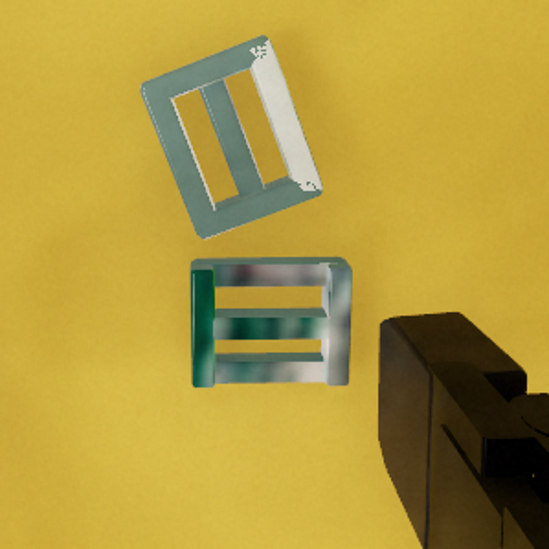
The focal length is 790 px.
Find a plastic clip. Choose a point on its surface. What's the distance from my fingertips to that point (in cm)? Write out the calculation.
Where the fingertips would meet: pixel (175, 381), depth ≈ 8.8 cm
Plastic clip: pixel (336, 335), depth ≈ 9.8 cm
Forward = object depth - fingertip depth = 9.8 - 8.8 = 1.0 cm
Right of the fingertips ≈ 2.0 cm
Down from the fingertips ≈ -0.4 cm
Straight-line distance = sqrt(forward^2 + right^2 + down^2) = sqrt(1.0^2 + 2.0^2 + (-0.4)^2) = 2.3 cm
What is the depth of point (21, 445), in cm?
10.6
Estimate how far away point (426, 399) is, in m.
0.070
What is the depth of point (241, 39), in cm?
9.5
